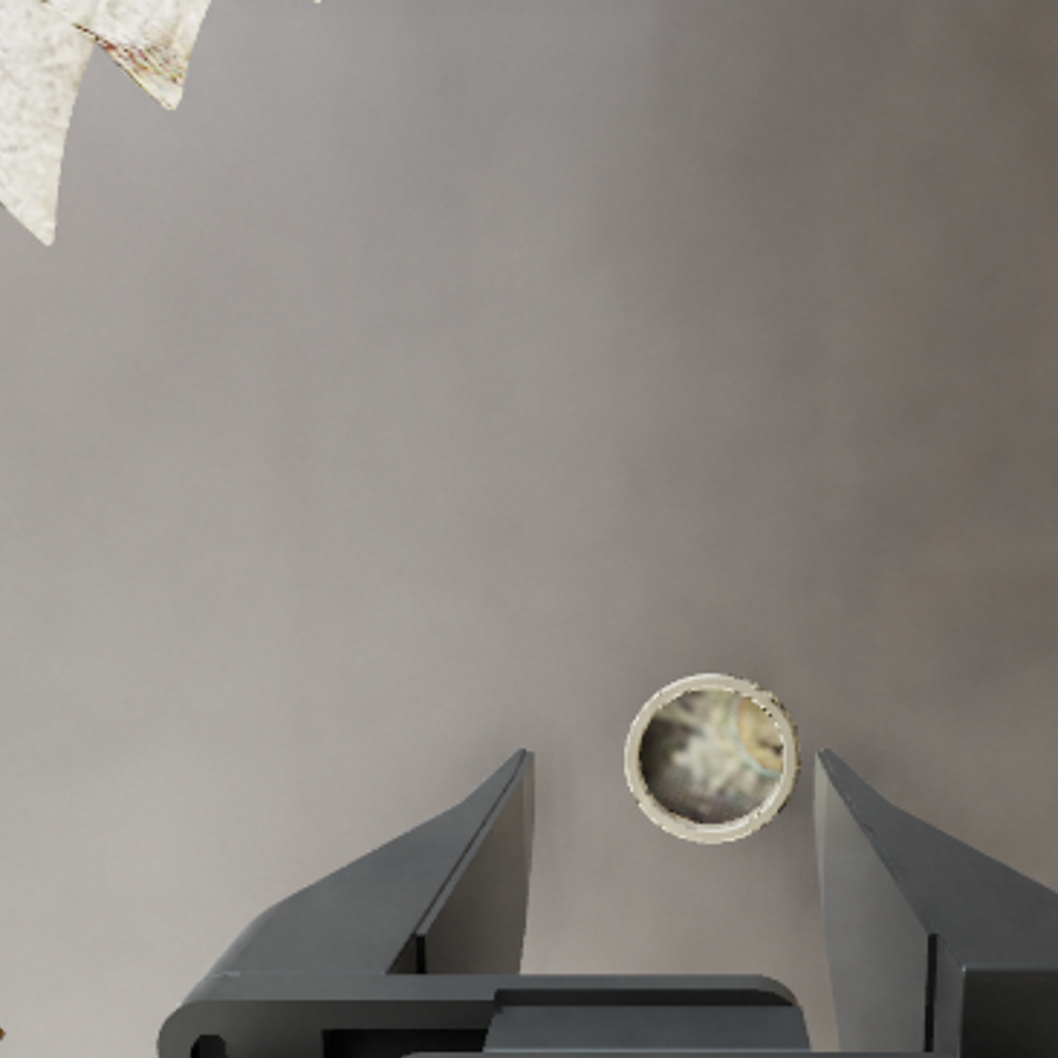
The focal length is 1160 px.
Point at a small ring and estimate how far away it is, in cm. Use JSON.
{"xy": [677, 689], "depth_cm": 20.1}
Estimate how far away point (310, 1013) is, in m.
0.107
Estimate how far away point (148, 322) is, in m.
0.192
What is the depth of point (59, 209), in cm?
19.0
